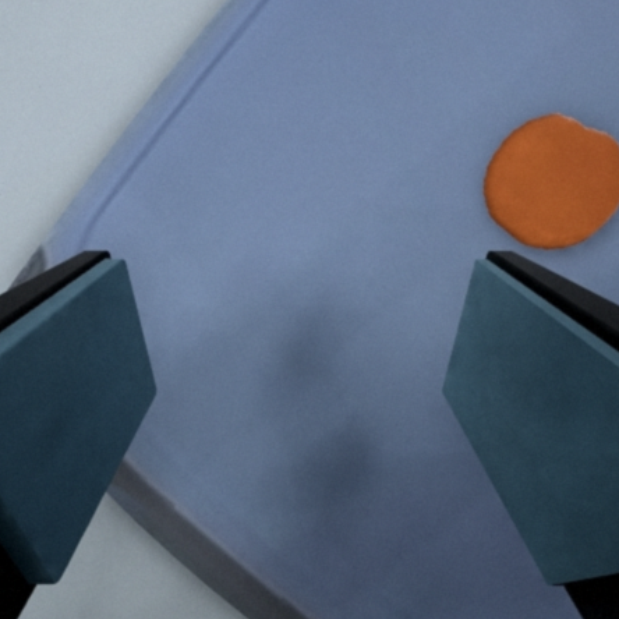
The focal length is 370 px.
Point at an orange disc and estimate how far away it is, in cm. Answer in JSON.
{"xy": [547, 158], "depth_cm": 11.9}
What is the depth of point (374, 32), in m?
0.123
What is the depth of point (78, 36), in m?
0.128
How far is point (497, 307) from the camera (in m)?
0.056
